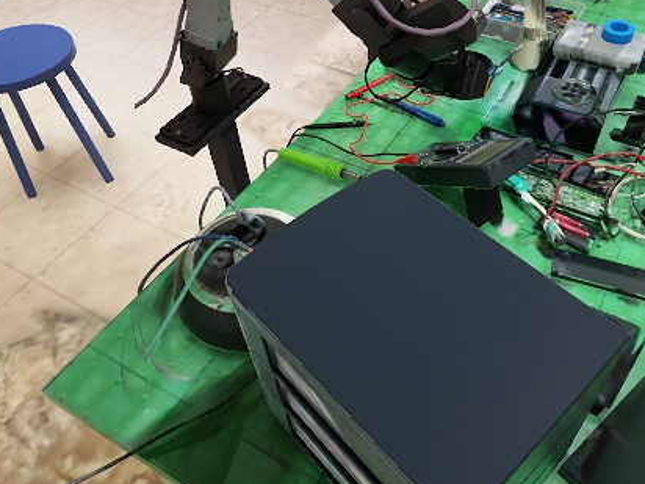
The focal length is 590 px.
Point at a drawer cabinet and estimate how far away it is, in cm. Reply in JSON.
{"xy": [421, 362], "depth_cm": 43.5}
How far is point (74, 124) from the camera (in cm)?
188.7
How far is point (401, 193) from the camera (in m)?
0.555
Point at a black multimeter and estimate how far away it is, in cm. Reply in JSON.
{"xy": [492, 162], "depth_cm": 72.9}
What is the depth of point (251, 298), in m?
0.477
